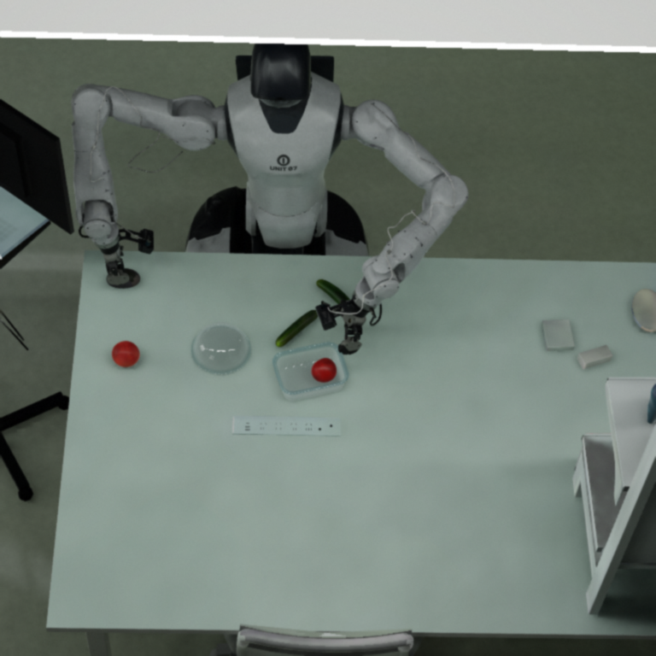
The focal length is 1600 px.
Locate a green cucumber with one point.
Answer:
(289,334)

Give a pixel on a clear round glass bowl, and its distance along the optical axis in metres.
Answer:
(234, 345), 4.471 metres

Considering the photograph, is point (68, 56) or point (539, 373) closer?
point (539, 373)

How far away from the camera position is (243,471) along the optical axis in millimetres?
4313

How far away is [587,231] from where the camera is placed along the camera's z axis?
5.82m

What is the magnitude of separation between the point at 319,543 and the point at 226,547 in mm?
244

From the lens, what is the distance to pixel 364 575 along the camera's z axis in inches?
163.51

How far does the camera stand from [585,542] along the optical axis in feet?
13.90

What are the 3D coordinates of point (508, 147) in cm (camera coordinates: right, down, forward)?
(68.1, -68.1, 603.3)

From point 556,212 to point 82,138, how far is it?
7.084 ft

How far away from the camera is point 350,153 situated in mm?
5980

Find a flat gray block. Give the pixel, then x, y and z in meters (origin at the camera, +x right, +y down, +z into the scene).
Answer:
(554, 339), at (0.649, 0.033, 4.583)

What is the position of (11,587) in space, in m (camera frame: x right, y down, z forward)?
(-0.970, 0.795, 4.910)

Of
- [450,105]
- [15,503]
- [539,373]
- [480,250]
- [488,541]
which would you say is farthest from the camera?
[450,105]

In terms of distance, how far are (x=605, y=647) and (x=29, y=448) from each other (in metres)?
1.93

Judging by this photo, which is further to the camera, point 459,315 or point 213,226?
point 213,226

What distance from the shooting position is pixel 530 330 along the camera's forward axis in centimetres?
462.5

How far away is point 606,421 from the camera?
445.7cm

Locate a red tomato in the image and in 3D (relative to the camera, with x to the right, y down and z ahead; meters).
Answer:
(319,372), at (-0.023, 0.124, 4.442)

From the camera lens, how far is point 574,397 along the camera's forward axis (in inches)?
177.09

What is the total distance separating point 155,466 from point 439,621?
86.8cm
